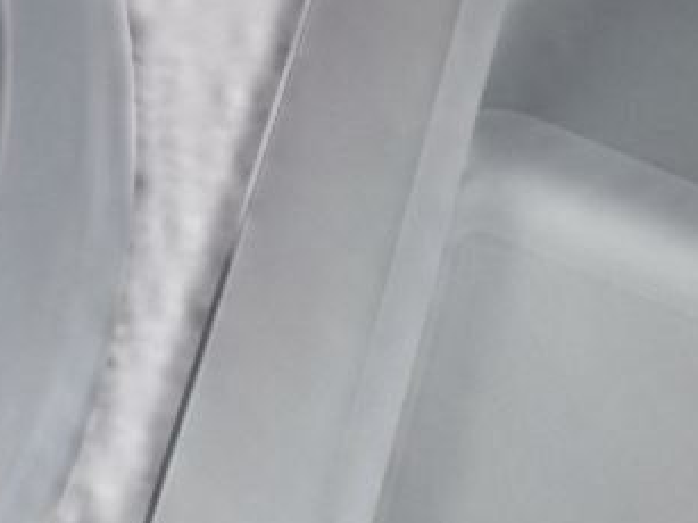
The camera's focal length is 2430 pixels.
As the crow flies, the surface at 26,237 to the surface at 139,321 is 0.016 meters.
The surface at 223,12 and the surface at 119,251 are 0.028 meters apart.
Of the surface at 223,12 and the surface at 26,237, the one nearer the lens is the surface at 26,237.
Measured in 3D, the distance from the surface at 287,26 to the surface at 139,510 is 0.039 meters.
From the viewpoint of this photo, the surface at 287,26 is 0.176 meters away.
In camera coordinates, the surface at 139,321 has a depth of 0.163 meters.
